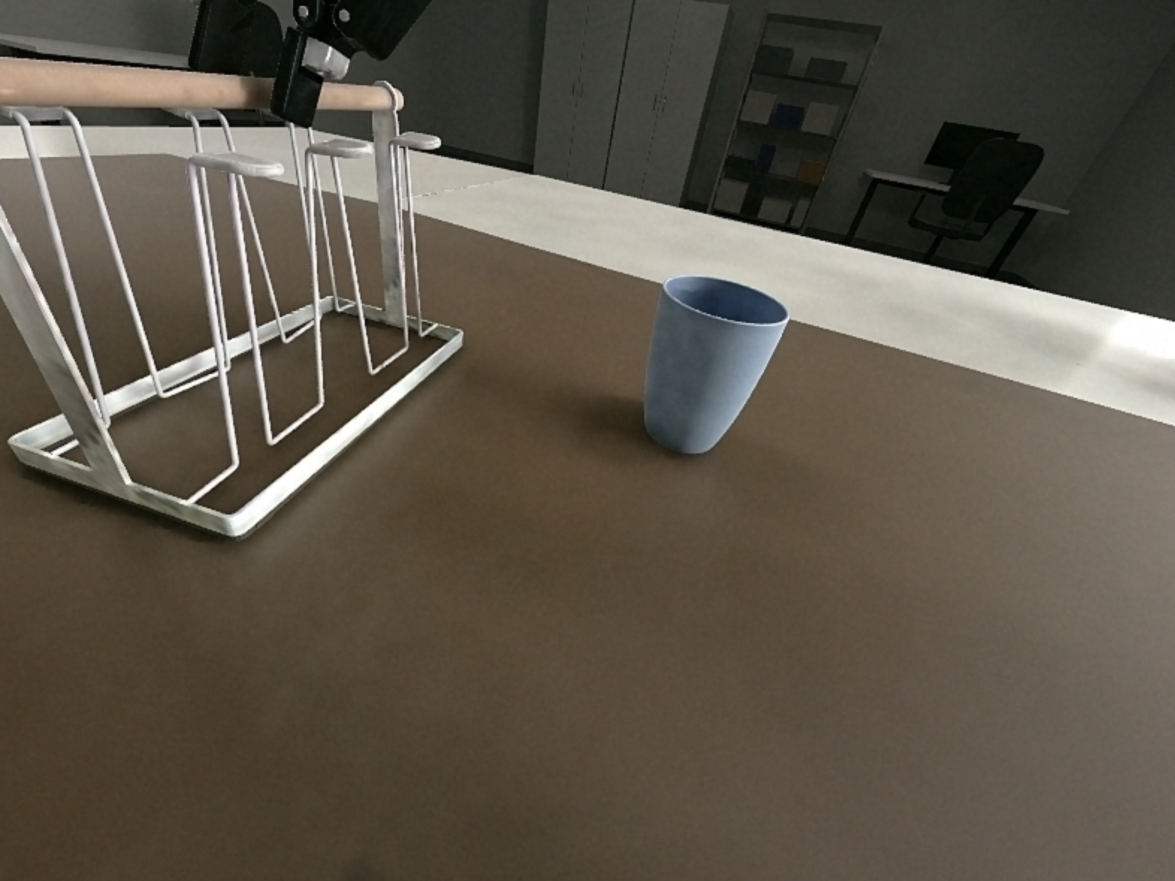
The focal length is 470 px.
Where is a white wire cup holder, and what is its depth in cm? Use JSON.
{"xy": [18, 90], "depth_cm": 14.9}
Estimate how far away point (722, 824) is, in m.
0.157
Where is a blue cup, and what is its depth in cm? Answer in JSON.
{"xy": [716, 326], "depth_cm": 25.8}
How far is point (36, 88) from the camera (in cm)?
15.3
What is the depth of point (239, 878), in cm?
13.1
